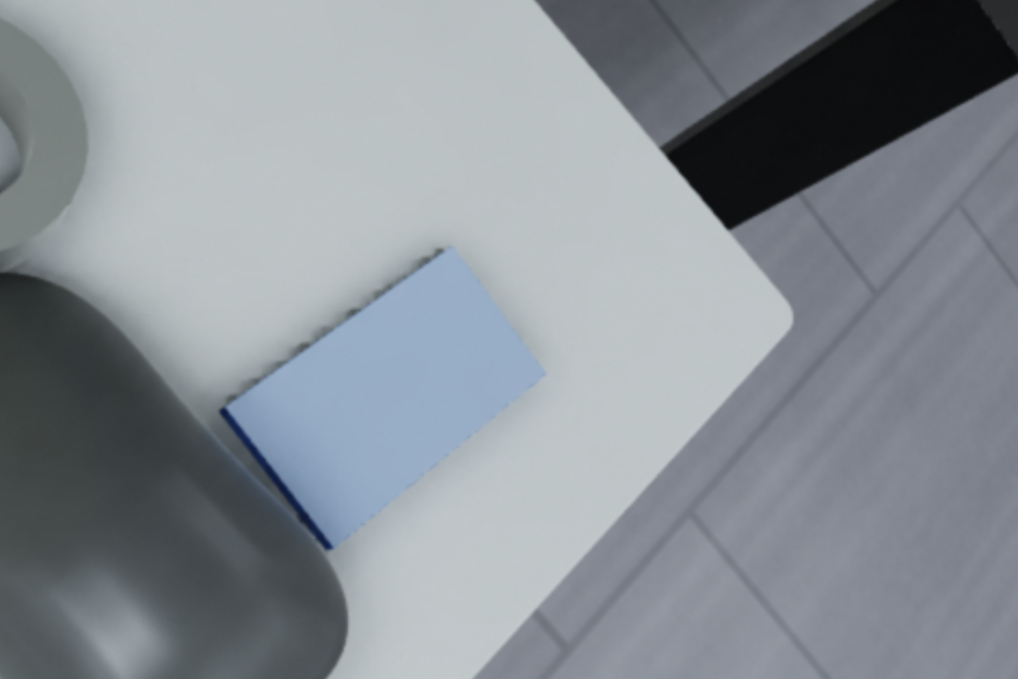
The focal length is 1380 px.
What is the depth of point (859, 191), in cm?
140.3
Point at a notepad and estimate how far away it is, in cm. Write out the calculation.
Position in the image: (444, 370)
Opposite edges: (335, 327), (436, 462)
Size in the image = √((436 − 335)² + (462 − 327)²) = 169 px
Physical size ≈ 3.8 cm
Distance = focal length × physical size ÷ size in the image = 1380 × 3.8 ÷ 169 = 31.0 cm
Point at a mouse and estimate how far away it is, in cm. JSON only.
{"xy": [55, 507], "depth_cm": 24.2}
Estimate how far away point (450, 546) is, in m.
0.315
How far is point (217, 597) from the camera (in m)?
0.251
